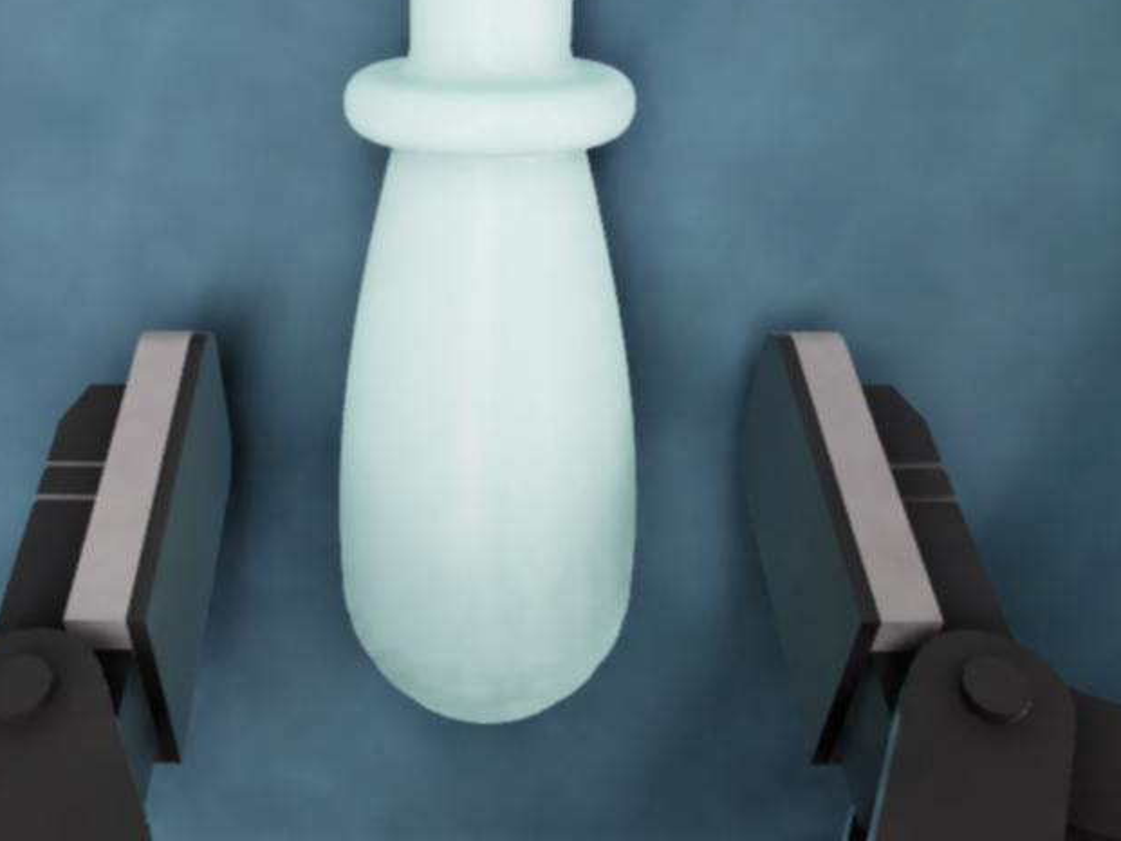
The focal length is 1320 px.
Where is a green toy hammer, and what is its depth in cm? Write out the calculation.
Pixel: (526, 287)
Opposite edges: (366, 262), (609, 262)
Apparent size = 609 - 366 = 243 px
Real size ≈ 2.3 cm
Depth = focal length · real size / apparent size = 1320 · 2.3 / 243 = 12.5 cm
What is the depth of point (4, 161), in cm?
14.3
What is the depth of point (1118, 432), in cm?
15.3
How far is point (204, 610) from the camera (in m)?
0.131
